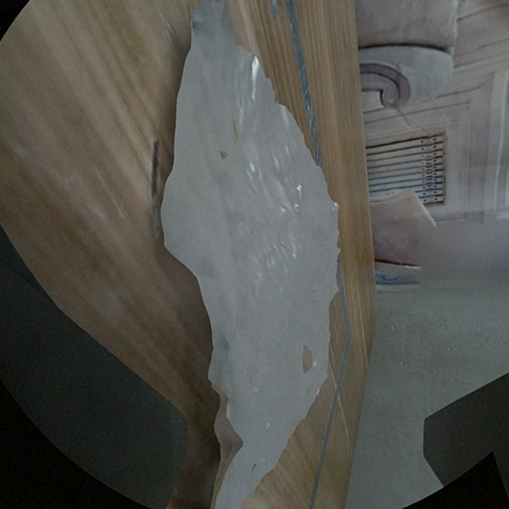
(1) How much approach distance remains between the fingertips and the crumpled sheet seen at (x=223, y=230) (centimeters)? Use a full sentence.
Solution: The forward offset of the crumpled sheet seen at (x=223, y=230) from the gripper's fingertips along the gripper's axis is 7.1 centimeters.
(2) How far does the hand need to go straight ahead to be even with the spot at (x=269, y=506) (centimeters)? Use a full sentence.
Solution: Along the tool axis, the spot at (x=269, y=506) sits beyond the tool tip by 13.5 centimeters.
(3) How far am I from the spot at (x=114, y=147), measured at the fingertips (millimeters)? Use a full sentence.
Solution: Distance from the claw tips to the spot at (x=114, y=147) is estimated at 112 millimeters.
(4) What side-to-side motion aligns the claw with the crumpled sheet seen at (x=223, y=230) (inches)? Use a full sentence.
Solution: Measured left/right from the fingertips, the crumpled sheet seen at (x=223, y=230) sits 1.4 inches left.
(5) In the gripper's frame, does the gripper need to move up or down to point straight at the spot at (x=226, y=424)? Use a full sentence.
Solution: In the end effector's frame, pointing straight at the spot at (x=226, y=424) requires the gripper to move down.
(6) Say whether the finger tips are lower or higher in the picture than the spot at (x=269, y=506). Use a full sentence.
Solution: In the picture, the finger tips appear higher than the spot at (x=269, y=506).
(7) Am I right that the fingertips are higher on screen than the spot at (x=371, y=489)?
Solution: Yes.
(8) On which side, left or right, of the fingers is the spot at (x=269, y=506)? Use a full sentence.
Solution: The side of the gripper that the spot at (x=269, y=506) is on is the left.
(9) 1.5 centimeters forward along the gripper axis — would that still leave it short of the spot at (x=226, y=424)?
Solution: Yes.
